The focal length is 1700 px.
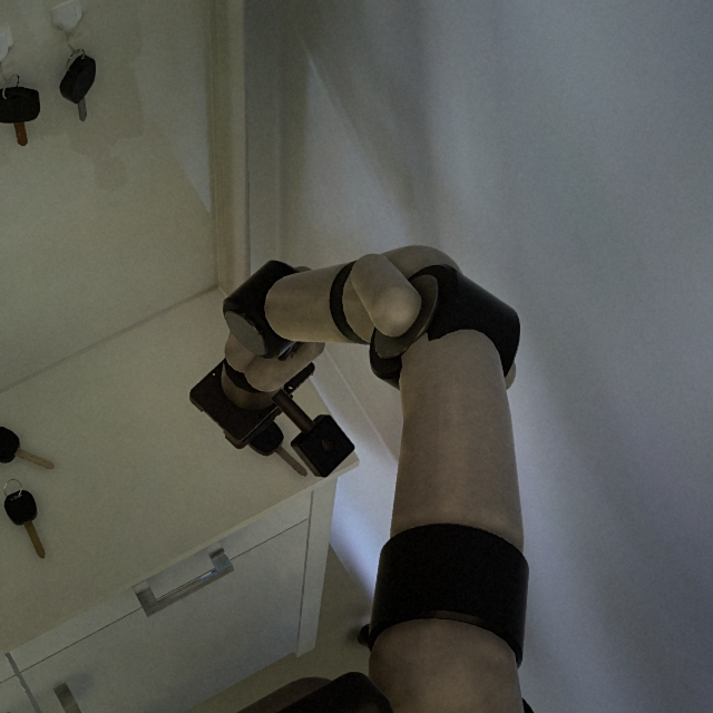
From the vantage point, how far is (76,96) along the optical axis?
1.264 metres

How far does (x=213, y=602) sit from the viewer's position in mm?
1893

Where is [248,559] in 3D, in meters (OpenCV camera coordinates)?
(-0.116, 0.218, 1.823)

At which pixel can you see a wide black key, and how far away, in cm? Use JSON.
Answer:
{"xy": [16, 111], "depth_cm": 125.3}

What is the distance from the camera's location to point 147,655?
1.939 meters

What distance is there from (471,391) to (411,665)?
0.651 feet

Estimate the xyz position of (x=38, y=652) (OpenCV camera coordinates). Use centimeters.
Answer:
(-31.9, 29.6, 170.0)

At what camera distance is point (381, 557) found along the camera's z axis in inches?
38.64

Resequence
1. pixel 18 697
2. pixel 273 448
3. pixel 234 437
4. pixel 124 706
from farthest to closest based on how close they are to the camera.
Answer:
pixel 124 706, pixel 18 697, pixel 273 448, pixel 234 437

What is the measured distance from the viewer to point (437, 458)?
1002mm

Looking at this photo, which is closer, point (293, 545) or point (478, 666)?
point (478, 666)

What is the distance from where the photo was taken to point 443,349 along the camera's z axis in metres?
1.074

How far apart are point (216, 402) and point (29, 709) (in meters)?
0.544

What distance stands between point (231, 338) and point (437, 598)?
0.576m

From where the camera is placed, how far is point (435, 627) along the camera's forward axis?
0.921 meters

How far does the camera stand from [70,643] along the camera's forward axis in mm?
1734

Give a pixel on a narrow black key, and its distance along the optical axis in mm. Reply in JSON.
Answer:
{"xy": [78, 76], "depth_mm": 1252}

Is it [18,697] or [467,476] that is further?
[18,697]

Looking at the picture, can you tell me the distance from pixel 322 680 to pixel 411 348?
220 millimetres
